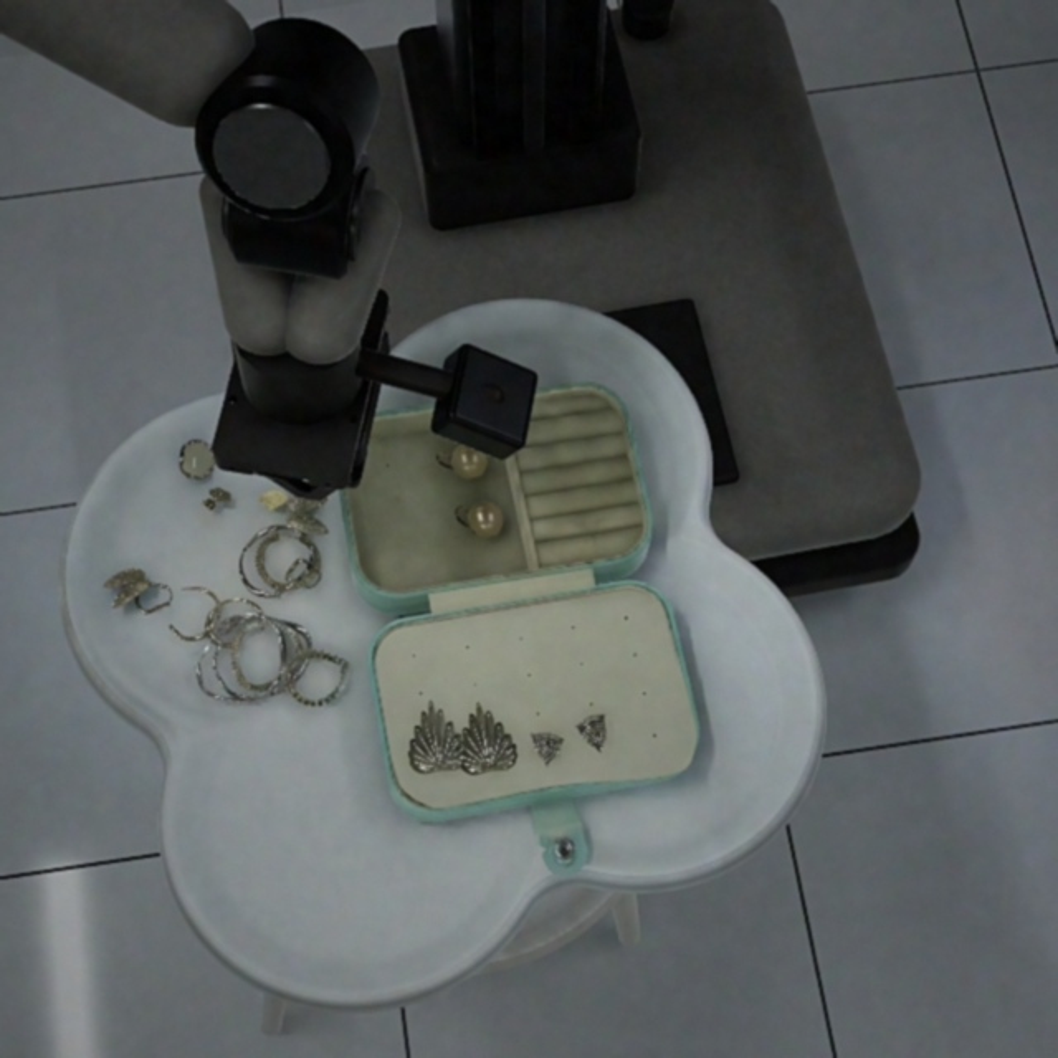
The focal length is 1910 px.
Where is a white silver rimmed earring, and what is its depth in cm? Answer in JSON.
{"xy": [199, 453], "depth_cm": 103.4}
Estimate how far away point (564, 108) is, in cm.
133.3
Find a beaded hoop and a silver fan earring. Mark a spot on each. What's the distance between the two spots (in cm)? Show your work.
Beaded hoop: at (321, 655), depth ≈ 99.5 cm
Silver fan earring: at (435, 756), depth ≈ 95.2 cm
Gap across the image ≈ 7.8 cm
Depth gap = 99.5 − 95.2 = 4.3 cm
Total distance = √(gap across the image² + depth gap²) = √(7.8² + 4.3²) = 8.9 cm
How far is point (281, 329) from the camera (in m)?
0.835
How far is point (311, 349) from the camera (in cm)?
83.6
